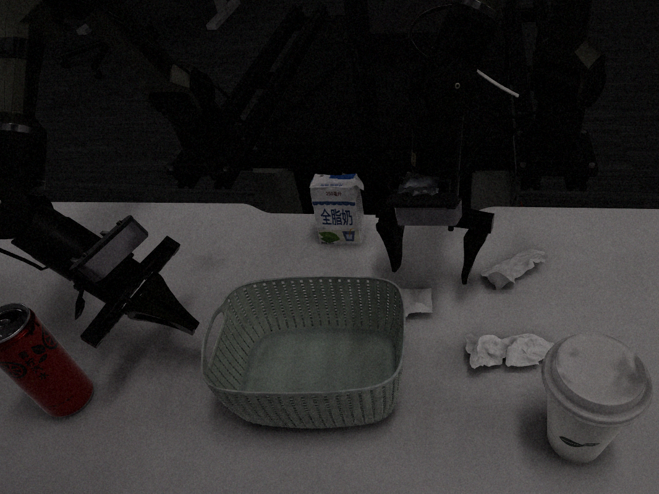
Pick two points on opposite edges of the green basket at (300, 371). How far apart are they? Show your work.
Actual size ≈ 17.0 cm
Edge pixels: (303, 276), (303, 428)
Size in the image = 428 - 276 = 152 px
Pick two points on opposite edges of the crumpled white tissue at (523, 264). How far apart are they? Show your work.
Actual size ≈ 8.8 cm
Edge pixels: (489, 281), (545, 254)
Size in the image = √((545 - 489)² + (281 - 254)²) = 62 px
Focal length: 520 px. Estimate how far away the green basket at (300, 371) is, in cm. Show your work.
Depth = focal length · actual size / size in the image = 520 · 17.0 / 152 = 58.2 cm
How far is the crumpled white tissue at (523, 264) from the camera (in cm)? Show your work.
Depth = focal length · actual size / size in the image = 520 · 8.8 / 62 = 73.8 cm
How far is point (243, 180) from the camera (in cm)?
224.0
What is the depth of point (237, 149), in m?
0.961
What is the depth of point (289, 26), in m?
1.416
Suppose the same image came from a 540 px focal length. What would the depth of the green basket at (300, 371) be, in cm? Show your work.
Depth = focal length · actual size / size in the image = 540 · 17.0 / 152 = 60.4 cm
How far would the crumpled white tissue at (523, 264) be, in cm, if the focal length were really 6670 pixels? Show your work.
Depth = focal length · actual size / size in the image = 6670 · 8.8 / 62 = 946.7 cm
